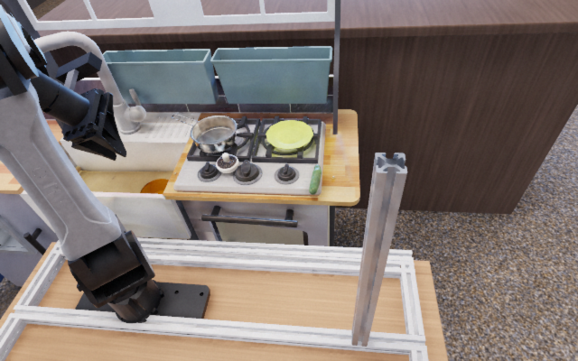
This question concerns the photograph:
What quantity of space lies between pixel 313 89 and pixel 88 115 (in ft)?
1.435

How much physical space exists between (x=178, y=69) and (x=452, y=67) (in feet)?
2.140

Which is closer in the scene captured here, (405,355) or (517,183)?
(405,355)

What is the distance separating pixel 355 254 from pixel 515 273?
32.15 inches

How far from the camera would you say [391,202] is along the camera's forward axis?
25.4 cm

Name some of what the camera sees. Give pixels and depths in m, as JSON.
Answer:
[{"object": "yellow green plate", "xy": [293, 134], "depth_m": 0.750}, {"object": "stove knob", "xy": [249, 174], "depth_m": 0.691}, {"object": "mushroom", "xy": [228, 160], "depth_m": 0.705}, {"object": "tap lever", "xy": [139, 110], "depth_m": 0.820}, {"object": "green vegetable", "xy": [316, 171], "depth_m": 0.673}]

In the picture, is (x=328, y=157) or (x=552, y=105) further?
(x=552, y=105)

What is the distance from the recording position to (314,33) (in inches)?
33.22

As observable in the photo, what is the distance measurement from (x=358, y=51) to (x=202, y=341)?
72.6 cm

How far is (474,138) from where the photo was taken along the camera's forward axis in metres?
1.029

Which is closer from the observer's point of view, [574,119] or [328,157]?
[328,157]

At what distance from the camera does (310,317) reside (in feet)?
1.690

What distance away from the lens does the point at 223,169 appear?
0.696 meters

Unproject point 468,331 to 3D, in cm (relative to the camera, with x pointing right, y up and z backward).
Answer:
(49.8, -42.0, -98.8)

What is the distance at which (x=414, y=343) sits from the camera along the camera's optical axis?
1.530 feet

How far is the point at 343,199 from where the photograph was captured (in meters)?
0.661

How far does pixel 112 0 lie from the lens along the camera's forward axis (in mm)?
1085

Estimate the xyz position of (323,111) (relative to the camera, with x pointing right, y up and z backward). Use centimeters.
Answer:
(8.3, 16.5, -84.8)
